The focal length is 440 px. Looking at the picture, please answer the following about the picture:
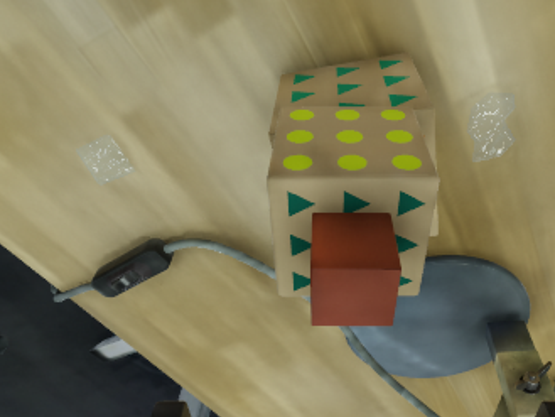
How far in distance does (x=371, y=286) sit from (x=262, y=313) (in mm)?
251

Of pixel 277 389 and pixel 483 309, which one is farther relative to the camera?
pixel 277 389

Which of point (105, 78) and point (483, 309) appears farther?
point (483, 309)

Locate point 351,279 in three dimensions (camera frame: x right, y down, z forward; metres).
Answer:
(0.021, 0.020, 0.122)

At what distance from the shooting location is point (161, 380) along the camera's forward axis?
5.867 feet

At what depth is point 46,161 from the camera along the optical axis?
0.291 m

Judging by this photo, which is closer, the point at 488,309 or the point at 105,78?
the point at 105,78

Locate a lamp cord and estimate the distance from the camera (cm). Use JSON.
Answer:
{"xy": [346, 331], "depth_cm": 32.7}

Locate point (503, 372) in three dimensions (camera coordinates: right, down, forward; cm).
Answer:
(16.0, 11.6, 29.8)

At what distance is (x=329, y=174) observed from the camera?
136mm

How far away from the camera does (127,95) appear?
0.850 ft

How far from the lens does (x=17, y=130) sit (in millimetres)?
280

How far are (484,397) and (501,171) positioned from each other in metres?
0.269

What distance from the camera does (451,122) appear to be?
0.249 metres

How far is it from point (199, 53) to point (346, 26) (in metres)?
0.078

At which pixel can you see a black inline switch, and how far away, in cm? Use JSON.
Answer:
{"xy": [134, 260], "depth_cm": 31.5}

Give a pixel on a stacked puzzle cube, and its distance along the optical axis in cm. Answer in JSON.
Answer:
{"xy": [382, 140], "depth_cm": 15.1}

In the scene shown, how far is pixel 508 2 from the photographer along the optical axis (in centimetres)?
20.8

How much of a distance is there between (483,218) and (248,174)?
0.160 m

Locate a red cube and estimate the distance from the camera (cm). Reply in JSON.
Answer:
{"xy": [368, 270], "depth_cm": 12.0}

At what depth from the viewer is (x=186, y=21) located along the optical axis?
0.758 ft
